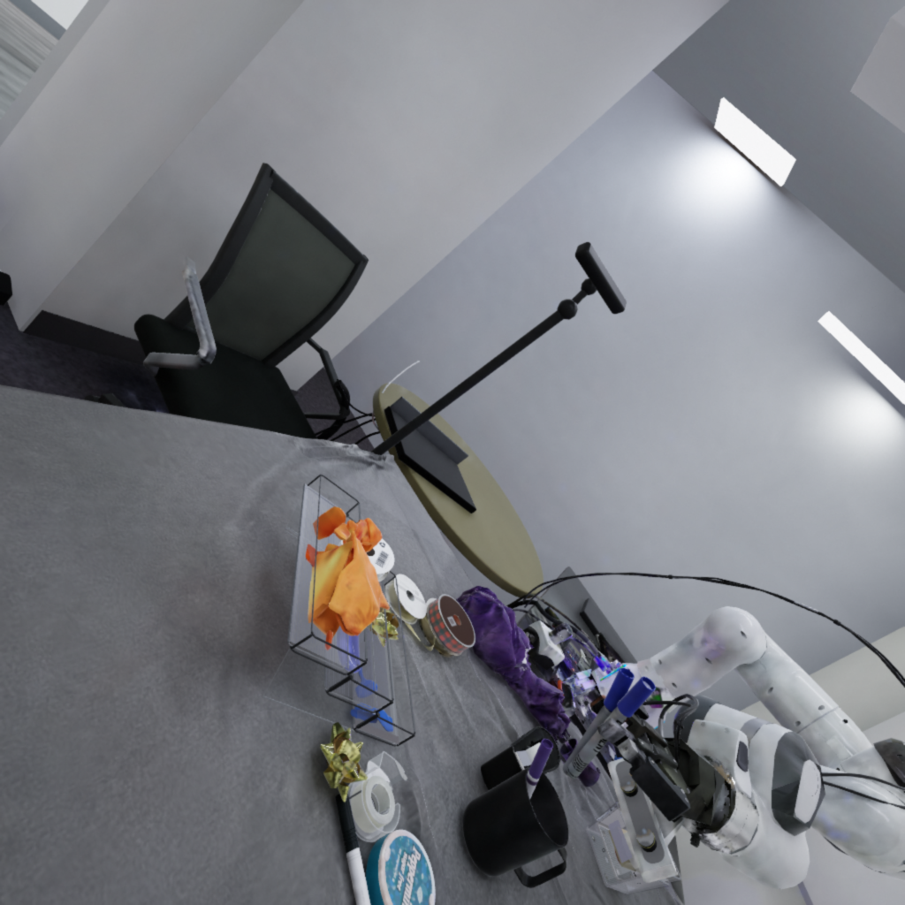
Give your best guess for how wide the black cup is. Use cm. 12.4
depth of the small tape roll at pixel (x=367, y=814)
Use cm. 46.2
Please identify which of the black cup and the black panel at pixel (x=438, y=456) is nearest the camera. black cup
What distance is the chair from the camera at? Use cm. 142.8
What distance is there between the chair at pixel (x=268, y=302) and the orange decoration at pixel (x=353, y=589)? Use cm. 119.3
